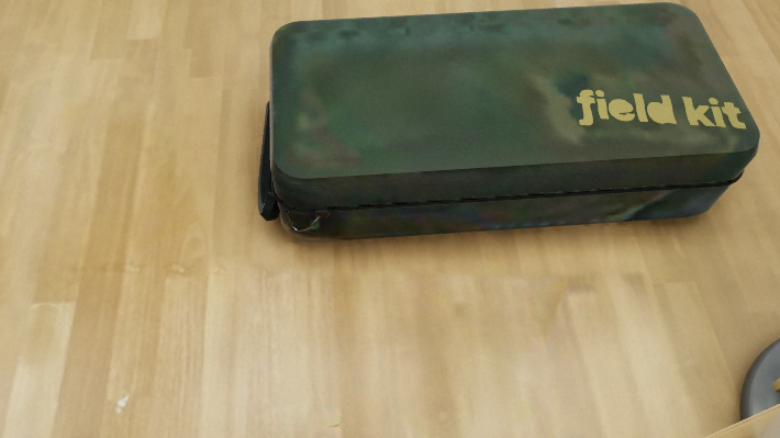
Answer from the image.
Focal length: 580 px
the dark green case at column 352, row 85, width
14.7 cm or so.

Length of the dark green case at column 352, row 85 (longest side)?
I make the dark green case at column 352, row 85 about 28.7 cm.

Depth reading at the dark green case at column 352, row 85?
The dark green case at column 352, row 85 sits about 35.5 cm away.

